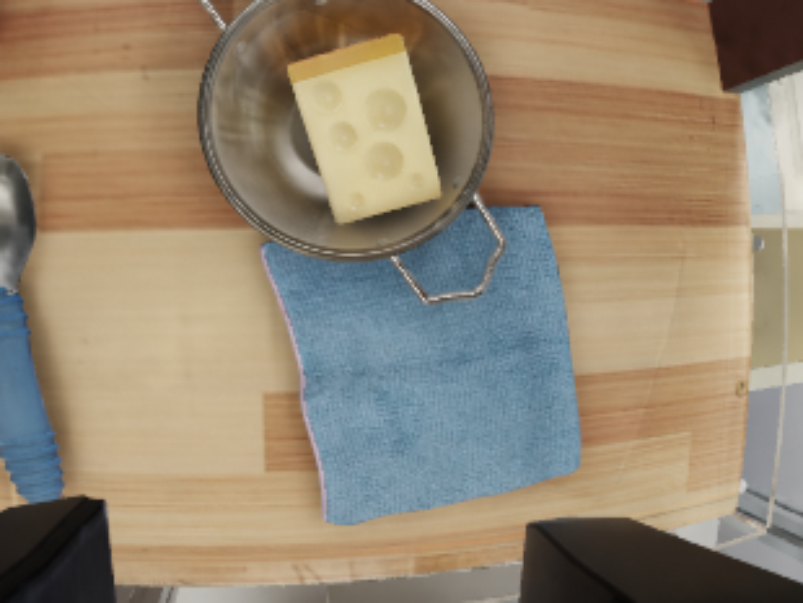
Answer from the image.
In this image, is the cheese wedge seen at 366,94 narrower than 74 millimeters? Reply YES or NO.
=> YES
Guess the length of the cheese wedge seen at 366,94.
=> About 55 millimeters
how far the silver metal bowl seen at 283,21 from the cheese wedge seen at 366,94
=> About 44 millimeters
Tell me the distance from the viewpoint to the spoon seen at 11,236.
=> About 213 millimeters
